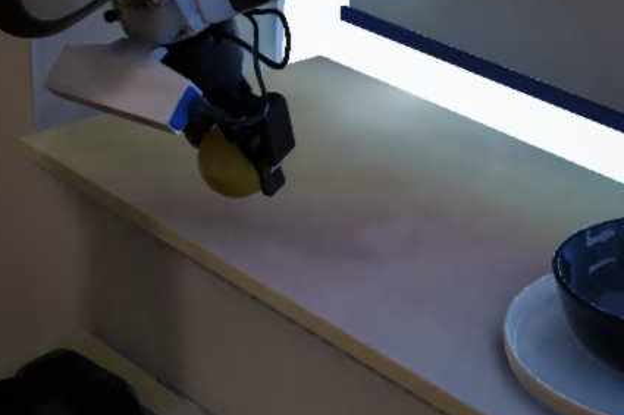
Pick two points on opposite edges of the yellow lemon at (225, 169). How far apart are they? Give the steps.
Real size ~ 5.7 cm
Opposite edges: (202, 140), (247, 196)
Size in pixels = sqrt((247 - 202)**2 + (196 - 140)**2) = 72 px
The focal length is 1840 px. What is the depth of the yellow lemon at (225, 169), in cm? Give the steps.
Distance = focal length * real size / size in pixels = 1840 * 5.7 / 72 = 145.7 cm
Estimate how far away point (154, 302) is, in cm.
162.5
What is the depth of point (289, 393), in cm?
147.8
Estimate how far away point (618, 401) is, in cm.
125.0
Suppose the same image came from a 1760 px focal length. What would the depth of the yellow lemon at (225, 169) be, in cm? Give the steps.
Distance = focal length * real size / size in pixels = 1760 * 5.7 / 72 = 139.3 cm
